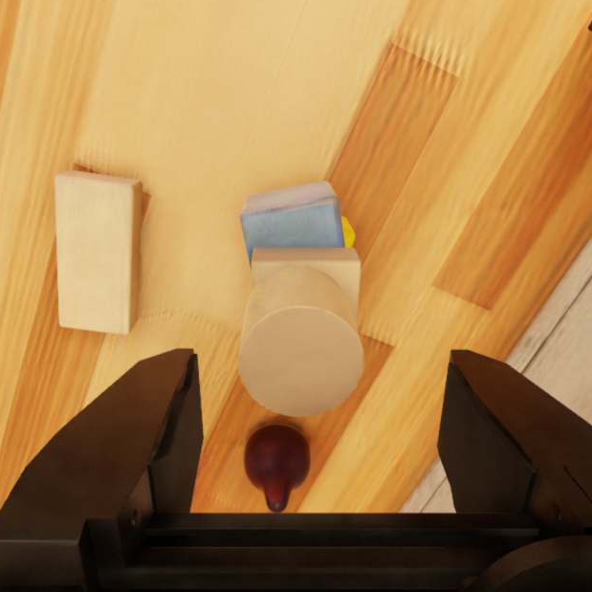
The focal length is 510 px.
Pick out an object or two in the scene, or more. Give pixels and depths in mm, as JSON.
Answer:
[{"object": "wooden cylinder block", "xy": [295, 312], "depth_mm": 112}, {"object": "blue block", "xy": [272, 228], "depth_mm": 150}]

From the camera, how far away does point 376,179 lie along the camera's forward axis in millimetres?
204

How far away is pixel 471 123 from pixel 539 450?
0.509 feet

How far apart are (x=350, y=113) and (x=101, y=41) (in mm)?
93

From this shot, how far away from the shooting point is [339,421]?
245mm

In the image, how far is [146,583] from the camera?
2.46 inches

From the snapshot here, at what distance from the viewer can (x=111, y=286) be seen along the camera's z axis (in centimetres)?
20.0

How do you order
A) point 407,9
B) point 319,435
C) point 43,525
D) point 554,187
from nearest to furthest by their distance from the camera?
point 43,525, point 407,9, point 554,187, point 319,435

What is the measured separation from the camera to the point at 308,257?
142mm

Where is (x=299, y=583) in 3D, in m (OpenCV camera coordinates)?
(0.001, 0.037, 0.063)

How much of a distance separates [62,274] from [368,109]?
133 millimetres

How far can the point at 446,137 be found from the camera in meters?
0.20

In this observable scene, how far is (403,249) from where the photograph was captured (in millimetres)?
215

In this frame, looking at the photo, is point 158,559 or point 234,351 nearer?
point 158,559

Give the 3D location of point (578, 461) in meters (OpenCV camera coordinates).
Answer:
(0.040, 0.023, 0.072)

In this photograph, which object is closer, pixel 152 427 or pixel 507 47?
pixel 152 427

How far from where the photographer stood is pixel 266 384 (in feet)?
0.39

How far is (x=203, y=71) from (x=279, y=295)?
0.362 feet
